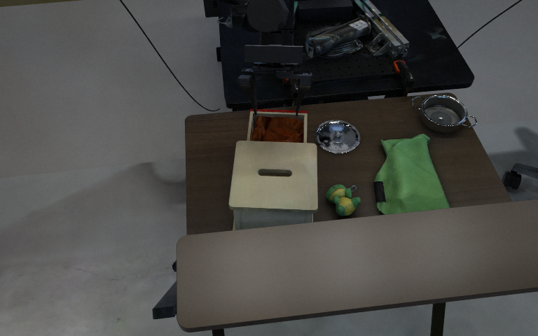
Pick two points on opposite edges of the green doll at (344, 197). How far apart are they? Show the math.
True size ≈ 5.9 cm
Edge pixels: (336, 184), (353, 210)
Apparent size = sqrt((353 - 336)^2 + (210 - 184)^2) = 31 px
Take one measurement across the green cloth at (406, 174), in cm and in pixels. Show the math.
True size ≈ 12.4 cm
Edge pixels: (374, 179), (435, 170)
Apparent size = sqrt((435 - 374)^2 + (179 - 170)^2) = 62 px
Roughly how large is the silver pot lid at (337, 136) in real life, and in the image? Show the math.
True size ≈ 9.7 cm
Edge pixels: (314, 136), (359, 136)
Apparent size = 359 - 314 = 45 px
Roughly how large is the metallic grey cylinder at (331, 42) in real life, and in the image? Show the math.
True size ≈ 17.6 cm
Edge pixels: (306, 51), (371, 29)
Apparent size = sqrt((371 - 306)^2 + (51 - 29)^2) = 69 px
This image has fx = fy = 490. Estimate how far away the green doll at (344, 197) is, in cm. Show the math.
Distance = focal length * true size / apparent size = 490 * 5.9 / 31 = 93.3 cm
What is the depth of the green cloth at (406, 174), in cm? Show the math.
Distance = focal length * true size / apparent size = 490 * 12.4 / 62 = 98.0 cm
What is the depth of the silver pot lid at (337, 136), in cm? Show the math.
Distance = focal length * true size / apparent size = 490 * 9.7 / 45 = 105.6 cm
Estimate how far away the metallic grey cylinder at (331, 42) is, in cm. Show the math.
Distance = focal length * true size / apparent size = 490 * 17.6 / 69 = 125.0 cm
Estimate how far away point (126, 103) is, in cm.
217.6
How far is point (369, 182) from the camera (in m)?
0.981
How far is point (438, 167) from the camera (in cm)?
100.5
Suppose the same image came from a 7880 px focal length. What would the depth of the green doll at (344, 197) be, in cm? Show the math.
Distance = focal length * true size / apparent size = 7880 * 5.9 / 31 = 1499.7 cm
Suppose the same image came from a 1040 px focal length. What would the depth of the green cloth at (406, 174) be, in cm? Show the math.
Distance = focal length * true size / apparent size = 1040 * 12.4 / 62 = 208.0 cm
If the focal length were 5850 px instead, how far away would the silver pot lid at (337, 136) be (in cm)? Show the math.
Distance = focal length * true size / apparent size = 5850 * 9.7 / 45 = 1261.0 cm
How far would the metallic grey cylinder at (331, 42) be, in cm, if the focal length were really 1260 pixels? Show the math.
Distance = focal length * true size / apparent size = 1260 * 17.6 / 69 = 321.4 cm
